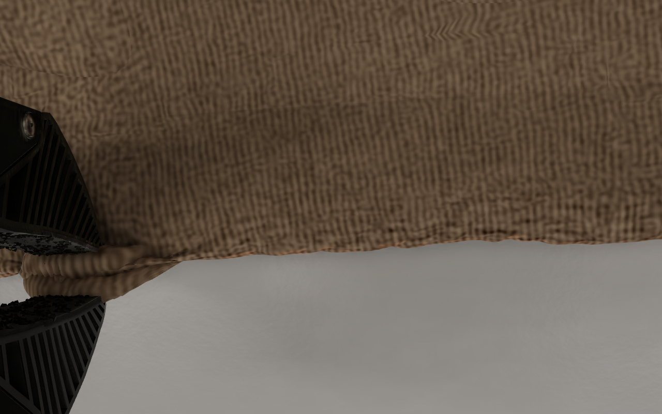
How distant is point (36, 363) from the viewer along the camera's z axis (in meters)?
0.15

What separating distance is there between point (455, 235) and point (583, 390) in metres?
0.10

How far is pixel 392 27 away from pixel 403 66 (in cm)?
1.0

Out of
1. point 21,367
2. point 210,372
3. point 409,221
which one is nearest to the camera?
point 21,367

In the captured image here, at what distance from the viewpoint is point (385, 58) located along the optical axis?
7.26 inches

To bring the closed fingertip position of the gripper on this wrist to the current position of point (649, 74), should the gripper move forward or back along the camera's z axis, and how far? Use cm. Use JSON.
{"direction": "back", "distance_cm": 2.1}

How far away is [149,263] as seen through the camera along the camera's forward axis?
198 mm

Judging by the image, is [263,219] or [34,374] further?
[263,219]

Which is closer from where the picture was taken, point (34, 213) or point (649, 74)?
point (34, 213)

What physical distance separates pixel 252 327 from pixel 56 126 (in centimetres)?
11.6

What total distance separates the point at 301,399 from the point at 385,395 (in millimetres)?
31

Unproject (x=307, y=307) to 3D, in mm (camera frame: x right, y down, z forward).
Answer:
(-8, 34, 249)

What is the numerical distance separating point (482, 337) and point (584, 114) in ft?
0.32

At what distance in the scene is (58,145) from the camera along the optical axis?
0.537 feet

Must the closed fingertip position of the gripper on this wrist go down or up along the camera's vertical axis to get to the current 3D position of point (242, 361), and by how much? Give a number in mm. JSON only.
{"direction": "down", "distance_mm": 38}

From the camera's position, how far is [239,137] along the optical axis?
7.60 inches

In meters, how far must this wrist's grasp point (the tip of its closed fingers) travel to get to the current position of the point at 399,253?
0.10

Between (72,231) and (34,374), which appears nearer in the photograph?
(34,374)

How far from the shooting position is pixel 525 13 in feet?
0.58

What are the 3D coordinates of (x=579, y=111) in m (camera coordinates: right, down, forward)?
(0.062, -0.024, 0.181)

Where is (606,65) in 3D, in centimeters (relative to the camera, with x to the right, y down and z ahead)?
(6.8, -3.5, 17.8)

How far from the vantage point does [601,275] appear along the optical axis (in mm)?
231

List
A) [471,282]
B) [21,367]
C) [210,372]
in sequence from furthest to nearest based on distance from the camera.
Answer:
[210,372], [471,282], [21,367]

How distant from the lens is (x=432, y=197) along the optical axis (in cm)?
19.0

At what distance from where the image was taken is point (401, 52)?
18.4cm

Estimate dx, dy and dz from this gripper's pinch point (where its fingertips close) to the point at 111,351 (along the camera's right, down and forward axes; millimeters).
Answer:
(-13, 35, 69)
